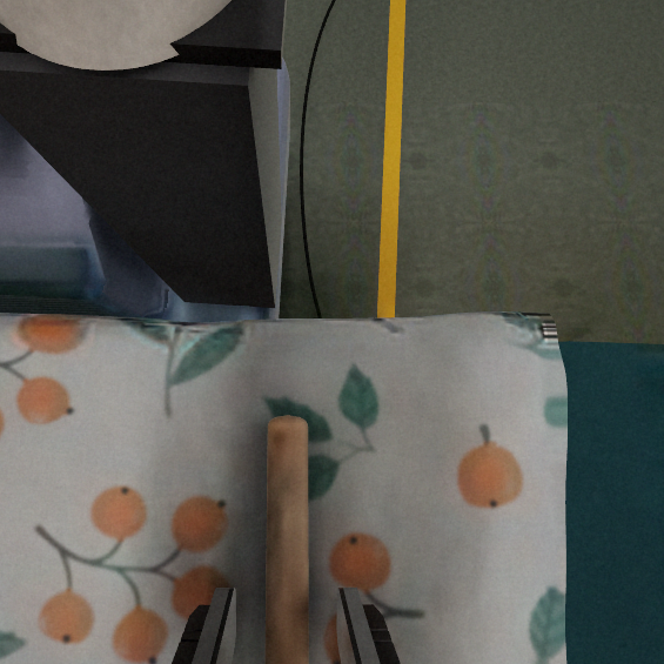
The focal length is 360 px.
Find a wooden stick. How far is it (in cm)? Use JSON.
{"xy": [281, 602], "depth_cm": 12.5}
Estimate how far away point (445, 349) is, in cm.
14.9
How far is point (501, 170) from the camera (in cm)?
96.9
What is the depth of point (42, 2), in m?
0.145
